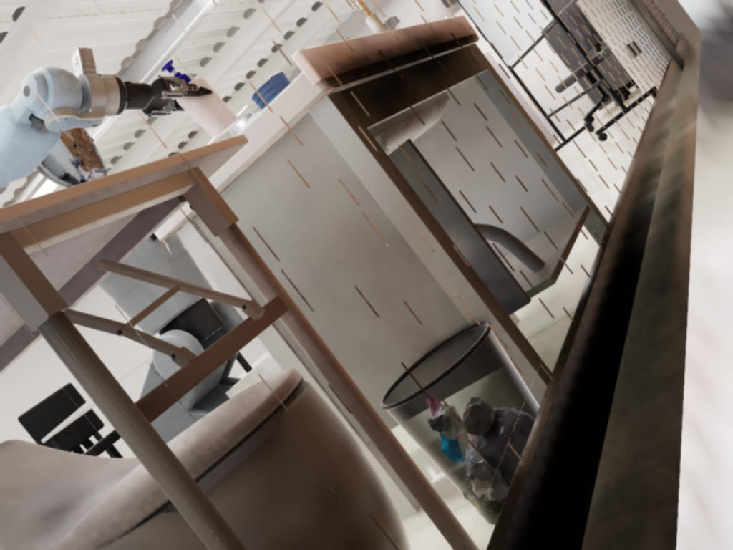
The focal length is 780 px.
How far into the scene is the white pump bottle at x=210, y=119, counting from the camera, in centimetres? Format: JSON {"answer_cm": 152}
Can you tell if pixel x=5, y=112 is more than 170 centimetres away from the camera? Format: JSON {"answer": false}
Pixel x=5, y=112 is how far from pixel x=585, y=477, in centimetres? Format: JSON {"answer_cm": 114}
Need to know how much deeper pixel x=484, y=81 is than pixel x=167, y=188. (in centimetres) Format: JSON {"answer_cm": 114}
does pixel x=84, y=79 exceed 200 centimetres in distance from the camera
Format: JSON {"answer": false}
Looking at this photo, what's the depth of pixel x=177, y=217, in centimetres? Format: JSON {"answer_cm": 151}
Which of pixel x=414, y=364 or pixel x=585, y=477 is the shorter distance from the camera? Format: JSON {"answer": "pixel x=585, y=477"}
